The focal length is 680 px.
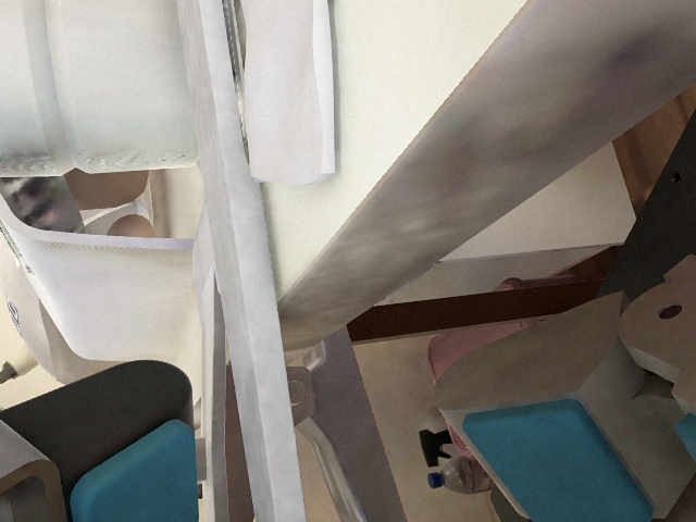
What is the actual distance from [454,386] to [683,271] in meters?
0.04

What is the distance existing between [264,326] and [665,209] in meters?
0.52

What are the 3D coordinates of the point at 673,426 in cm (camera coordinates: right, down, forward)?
(4.3, 2.2, 8.9)

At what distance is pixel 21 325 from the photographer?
1.464ft

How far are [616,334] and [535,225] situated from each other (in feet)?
3.20

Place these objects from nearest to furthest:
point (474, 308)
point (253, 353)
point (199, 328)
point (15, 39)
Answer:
point (253, 353) < point (15, 39) < point (199, 328) < point (474, 308)

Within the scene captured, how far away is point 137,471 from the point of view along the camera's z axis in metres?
0.09

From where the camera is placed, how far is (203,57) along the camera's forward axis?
10.5 centimetres

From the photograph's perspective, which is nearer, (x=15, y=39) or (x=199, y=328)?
(x=15, y=39)

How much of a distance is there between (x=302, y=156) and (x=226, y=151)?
3.3cm

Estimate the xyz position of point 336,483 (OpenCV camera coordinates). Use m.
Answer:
(-0.003, 0.049, 0.149)

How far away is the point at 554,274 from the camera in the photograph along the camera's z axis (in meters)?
1.21

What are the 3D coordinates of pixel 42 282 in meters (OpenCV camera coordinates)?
(-0.098, 0.007, 0.218)

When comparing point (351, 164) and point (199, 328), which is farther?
point (199, 328)

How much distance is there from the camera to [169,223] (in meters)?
0.30

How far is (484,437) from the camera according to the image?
95 mm

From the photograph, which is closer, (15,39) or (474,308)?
(15,39)

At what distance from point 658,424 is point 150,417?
69 millimetres

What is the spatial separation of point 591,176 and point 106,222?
2.621ft

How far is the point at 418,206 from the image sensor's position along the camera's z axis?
6.3 centimetres

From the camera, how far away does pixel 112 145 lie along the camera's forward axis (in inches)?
5.74

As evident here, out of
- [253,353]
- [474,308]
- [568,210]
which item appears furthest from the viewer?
[568,210]

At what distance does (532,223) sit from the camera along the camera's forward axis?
3.379ft
